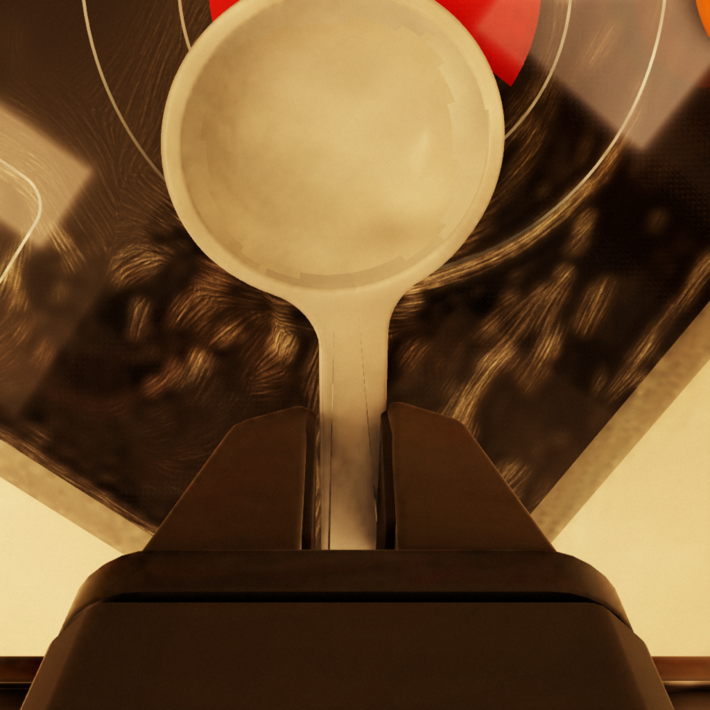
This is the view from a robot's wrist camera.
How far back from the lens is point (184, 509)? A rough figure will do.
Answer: 8 centimeters
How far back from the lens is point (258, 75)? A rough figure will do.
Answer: 10 centimeters
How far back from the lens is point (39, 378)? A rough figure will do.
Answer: 14 centimeters
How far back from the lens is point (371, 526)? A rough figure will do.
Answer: 11 centimeters
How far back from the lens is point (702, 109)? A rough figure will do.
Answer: 13 centimeters
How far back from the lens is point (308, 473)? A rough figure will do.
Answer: 9 centimeters
